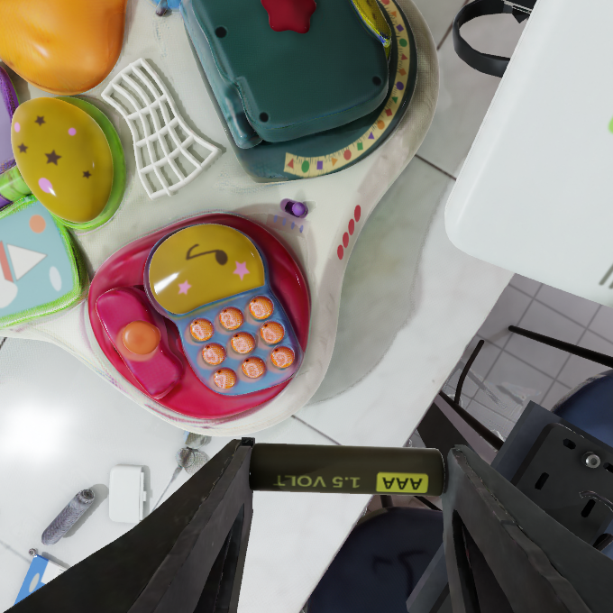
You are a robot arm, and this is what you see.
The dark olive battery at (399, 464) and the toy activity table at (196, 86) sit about 30 centimeters from each other.
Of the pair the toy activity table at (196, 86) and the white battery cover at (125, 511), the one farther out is the white battery cover.
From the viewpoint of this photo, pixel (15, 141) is 29 centimeters away.
